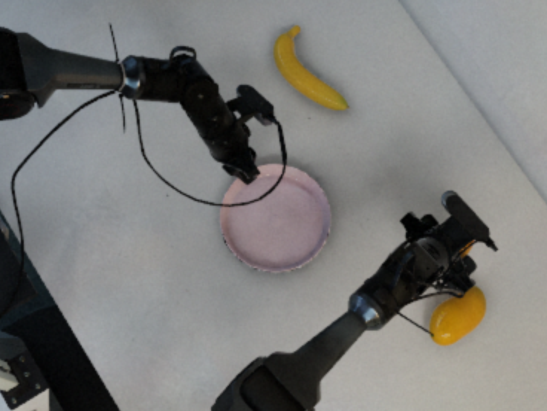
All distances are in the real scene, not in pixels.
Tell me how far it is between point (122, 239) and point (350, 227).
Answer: 1.2 ft
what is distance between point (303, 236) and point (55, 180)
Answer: 1.4 ft
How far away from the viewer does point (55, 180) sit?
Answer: 4.2 ft
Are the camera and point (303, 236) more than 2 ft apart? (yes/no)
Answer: yes
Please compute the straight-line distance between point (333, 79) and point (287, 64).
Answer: 0.3 ft
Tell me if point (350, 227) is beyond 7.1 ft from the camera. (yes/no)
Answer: no
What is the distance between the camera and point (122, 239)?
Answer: 4.1 ft
